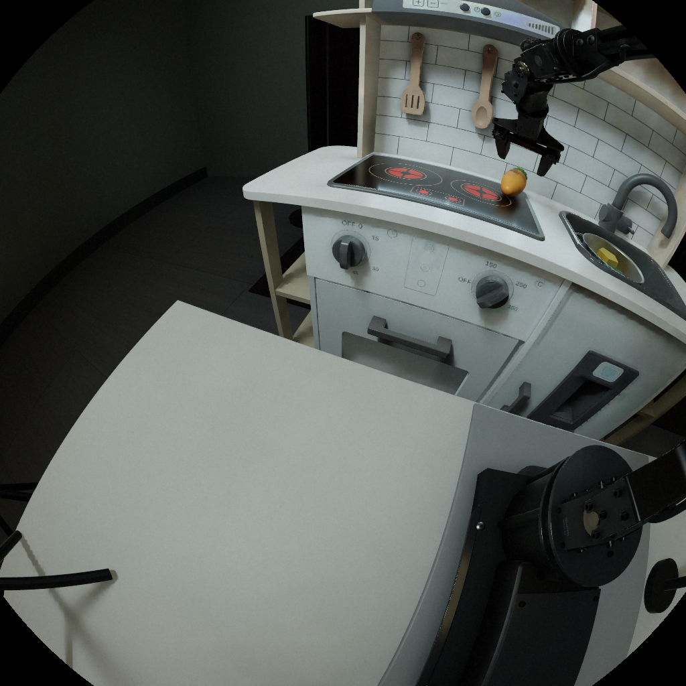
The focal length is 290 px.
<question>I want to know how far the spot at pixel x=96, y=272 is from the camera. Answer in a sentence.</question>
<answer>The spot at pixel x=96, y=272 lies at roughly 120 cm from the camera.</answer>
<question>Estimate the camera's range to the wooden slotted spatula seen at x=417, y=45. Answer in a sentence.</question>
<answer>The picture puts the wooden slotted spatula seen at x=417, y=45 at a depth of 28 cm.</answer>
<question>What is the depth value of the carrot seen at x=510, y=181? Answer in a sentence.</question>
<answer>The picture puts the carrot seen at x=510, y=181 at a depth of 32 cm.</answer>
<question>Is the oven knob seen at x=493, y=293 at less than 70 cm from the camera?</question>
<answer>Yes.</answer>
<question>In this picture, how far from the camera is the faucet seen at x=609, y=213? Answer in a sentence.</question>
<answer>Relative to the camera, the faucet seen at x=609, y=213 sits at a depth of 31 cm.</answer>
